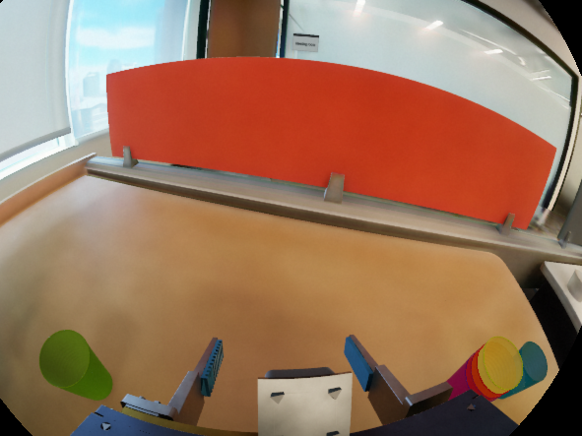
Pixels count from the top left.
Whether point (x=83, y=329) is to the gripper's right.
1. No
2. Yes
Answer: 1
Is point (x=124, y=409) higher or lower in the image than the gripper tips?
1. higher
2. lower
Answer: 2
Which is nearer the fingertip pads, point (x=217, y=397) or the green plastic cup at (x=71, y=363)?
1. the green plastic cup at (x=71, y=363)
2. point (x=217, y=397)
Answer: 2
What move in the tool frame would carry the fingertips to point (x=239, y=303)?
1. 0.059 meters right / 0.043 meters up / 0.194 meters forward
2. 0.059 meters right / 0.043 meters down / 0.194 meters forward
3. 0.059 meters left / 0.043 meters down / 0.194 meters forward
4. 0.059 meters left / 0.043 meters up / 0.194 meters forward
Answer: 3
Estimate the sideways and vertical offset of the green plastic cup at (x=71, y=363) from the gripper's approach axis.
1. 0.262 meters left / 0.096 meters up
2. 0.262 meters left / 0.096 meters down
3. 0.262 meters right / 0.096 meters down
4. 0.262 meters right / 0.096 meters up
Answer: 2
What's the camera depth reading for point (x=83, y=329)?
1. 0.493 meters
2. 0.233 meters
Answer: 2
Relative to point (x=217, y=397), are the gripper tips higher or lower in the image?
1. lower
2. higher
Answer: 2
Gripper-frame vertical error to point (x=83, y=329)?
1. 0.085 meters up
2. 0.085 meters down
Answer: 2
